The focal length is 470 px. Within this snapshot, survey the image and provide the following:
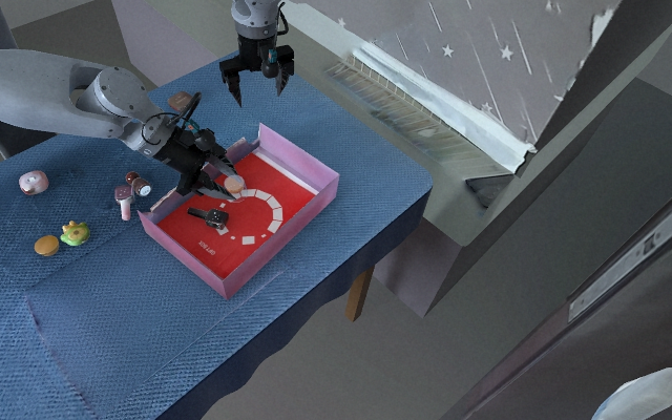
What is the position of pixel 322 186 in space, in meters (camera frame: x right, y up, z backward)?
(-0.028, 0.050, -1.007)

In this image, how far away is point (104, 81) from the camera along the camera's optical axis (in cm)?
69.2

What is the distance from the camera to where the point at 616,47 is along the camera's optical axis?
1.06 meters

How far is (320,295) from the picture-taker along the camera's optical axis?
94.4 cm

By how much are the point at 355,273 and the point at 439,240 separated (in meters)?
0.41

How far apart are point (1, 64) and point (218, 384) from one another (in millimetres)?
590

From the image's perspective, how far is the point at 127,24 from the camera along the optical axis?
2.12 m

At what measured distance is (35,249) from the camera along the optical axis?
85.4 centimetres

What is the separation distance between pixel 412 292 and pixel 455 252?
1.124 ft

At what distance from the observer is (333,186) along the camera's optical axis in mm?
957

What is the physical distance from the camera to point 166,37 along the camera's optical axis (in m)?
1.90

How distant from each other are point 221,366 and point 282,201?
35.1 cm

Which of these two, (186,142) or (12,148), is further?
(12,148)

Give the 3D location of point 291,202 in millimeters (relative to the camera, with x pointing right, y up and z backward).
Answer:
(-92, 16, -979)

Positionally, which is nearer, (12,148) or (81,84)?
(81,84)

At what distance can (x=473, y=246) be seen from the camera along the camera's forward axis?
144.3 cm

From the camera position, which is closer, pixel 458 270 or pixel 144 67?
pixel 458 270
